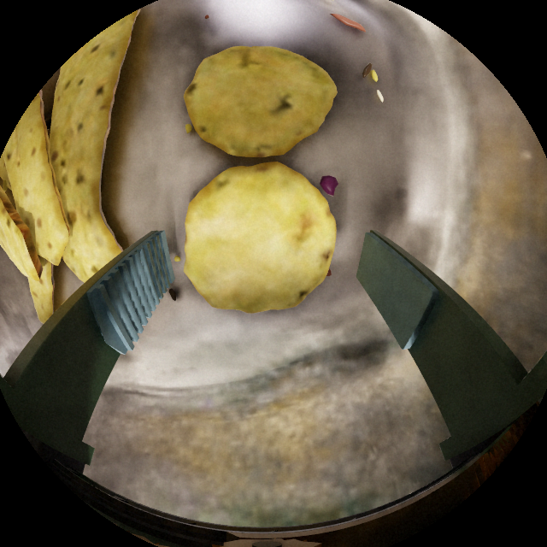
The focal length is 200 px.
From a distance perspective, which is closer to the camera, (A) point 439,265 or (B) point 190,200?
(B) point 190,200

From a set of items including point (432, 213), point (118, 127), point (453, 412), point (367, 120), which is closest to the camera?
point (453, 412)

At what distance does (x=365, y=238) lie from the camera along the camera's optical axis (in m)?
0.081

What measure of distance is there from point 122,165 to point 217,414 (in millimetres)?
156

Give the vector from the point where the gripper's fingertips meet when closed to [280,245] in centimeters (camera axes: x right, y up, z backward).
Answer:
(0.7, 0.5, -1.1)

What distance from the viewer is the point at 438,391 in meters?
0.036

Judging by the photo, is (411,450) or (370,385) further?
(370,385)

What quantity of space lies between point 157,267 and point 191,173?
0.155 ft

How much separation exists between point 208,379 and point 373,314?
0.127m

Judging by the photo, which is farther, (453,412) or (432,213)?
(432,213)

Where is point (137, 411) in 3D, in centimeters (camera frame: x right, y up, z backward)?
(-9.8, -10.0, -10.0)

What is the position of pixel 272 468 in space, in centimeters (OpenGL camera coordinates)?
(-0.1, -10.6, -7.5)

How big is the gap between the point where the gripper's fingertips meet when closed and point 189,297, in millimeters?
57

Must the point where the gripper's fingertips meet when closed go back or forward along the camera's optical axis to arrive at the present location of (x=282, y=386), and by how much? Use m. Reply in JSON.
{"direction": "forward", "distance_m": 0.038}

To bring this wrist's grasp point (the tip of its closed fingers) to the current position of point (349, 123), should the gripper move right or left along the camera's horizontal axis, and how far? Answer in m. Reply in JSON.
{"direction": "right", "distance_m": 0.046}

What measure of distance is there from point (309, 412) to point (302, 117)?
161 mm

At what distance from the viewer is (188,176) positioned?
85mm

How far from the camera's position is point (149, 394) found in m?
0.111

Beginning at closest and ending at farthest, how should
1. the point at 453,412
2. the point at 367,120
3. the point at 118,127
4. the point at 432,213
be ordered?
the point at 453,412
the point at 118,127
the point at 367,120
the point at 432,213

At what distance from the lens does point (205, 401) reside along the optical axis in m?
0.114

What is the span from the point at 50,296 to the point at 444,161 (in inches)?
11.17

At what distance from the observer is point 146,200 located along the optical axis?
0.282ft

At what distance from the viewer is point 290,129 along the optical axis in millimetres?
74

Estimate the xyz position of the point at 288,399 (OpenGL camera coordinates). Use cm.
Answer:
(1.0, -8.3, -11.6)

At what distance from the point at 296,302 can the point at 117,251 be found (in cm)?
10.0

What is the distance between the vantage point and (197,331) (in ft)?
0.397

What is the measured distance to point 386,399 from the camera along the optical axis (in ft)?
0.333
